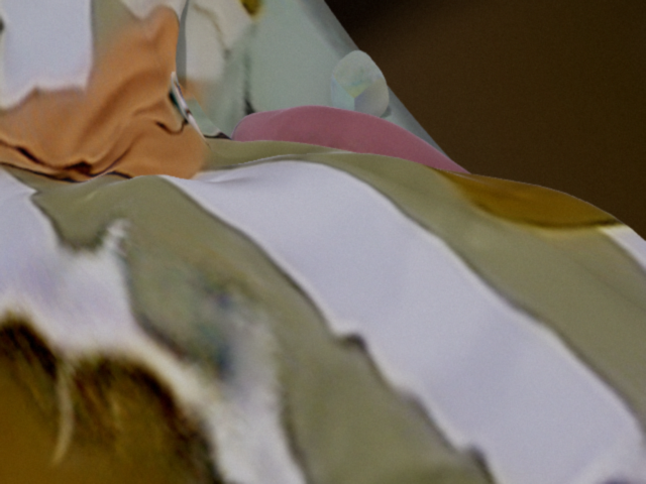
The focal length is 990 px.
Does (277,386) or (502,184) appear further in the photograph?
(502,184)

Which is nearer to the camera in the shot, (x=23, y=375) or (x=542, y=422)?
(x=542, y=422)

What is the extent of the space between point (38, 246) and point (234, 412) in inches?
6.25

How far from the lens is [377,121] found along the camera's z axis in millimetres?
658

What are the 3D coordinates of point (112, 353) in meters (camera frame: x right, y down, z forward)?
(-0.115, 0.061, 0.542)

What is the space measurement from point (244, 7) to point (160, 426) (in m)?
0.379

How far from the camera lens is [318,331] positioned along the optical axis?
1.679 ft

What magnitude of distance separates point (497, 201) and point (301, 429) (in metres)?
0.168

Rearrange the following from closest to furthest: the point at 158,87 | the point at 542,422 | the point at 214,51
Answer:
the point at 542,422 → the point at 158,87 → the point at 214,51

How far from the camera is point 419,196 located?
21.84 inches

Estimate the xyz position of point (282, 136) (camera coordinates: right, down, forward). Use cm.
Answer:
(-2.7, -7.1, 66.5)

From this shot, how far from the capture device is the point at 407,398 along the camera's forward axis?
19.49 inches

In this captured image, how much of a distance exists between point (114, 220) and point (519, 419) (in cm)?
24.3

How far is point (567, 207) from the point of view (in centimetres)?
55.7

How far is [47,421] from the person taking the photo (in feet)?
1.853

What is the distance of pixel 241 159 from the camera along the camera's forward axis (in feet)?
2.071

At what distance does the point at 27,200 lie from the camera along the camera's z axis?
2.003ft

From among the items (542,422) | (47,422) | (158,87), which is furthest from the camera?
(158,87)

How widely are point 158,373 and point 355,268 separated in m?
0.119

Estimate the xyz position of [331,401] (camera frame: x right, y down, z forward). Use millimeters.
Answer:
(4, 81, 503)

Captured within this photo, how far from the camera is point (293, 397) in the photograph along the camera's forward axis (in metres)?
0.511

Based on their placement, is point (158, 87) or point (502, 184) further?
point (158, 87)

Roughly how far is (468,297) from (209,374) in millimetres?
142
